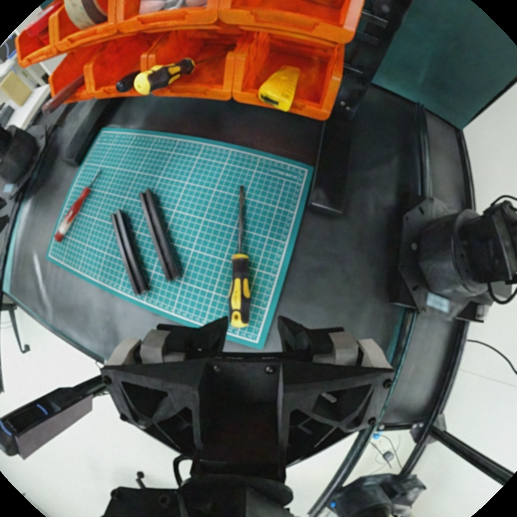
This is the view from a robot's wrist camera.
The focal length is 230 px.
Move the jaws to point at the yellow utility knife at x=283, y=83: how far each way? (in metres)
right: 0.030, up: 0.233
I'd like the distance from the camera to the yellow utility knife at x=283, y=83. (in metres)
0.186
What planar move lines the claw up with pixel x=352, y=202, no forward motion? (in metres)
right: 0.160, up: 0.122
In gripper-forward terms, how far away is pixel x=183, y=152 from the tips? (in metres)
0.193
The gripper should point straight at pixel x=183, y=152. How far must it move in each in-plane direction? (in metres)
left: 0.125, up: 0.210
